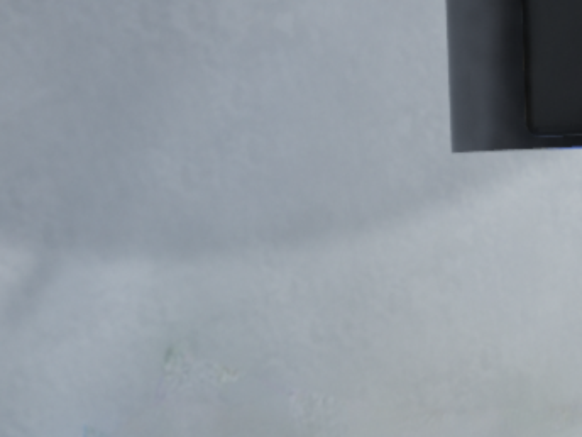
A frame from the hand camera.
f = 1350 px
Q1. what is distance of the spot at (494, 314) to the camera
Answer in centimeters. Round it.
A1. 124

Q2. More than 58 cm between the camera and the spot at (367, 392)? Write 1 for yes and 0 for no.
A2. 1

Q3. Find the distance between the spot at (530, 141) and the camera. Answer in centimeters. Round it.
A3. 12

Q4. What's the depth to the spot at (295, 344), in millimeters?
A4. 1154

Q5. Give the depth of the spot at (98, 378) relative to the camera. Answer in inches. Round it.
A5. 42

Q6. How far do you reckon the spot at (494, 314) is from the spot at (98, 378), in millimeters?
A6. 382

